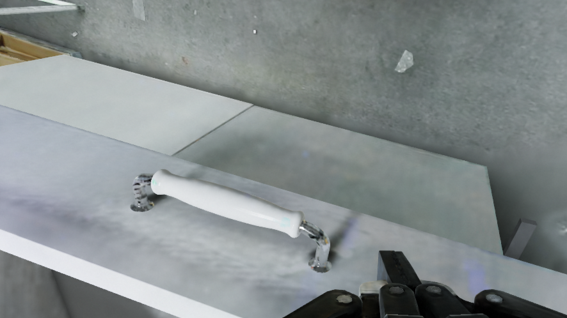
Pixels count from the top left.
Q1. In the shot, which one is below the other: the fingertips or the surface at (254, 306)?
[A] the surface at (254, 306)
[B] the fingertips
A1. [A]

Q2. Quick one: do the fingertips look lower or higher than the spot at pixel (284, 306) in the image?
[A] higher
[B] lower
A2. [A]

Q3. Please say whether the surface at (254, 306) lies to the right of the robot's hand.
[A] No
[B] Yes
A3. [A]

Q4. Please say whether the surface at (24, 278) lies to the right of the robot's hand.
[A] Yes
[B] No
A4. [B]

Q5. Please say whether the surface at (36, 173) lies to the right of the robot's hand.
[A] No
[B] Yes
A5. [A]

